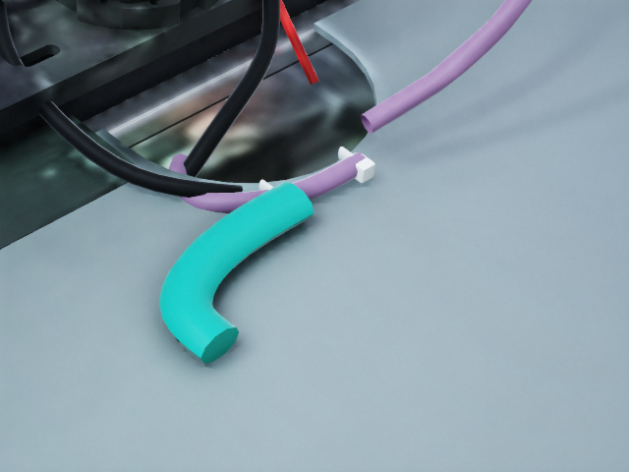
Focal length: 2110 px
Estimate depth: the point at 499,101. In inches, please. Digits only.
28.7
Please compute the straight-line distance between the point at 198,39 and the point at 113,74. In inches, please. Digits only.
1.7
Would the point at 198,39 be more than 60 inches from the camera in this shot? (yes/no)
no
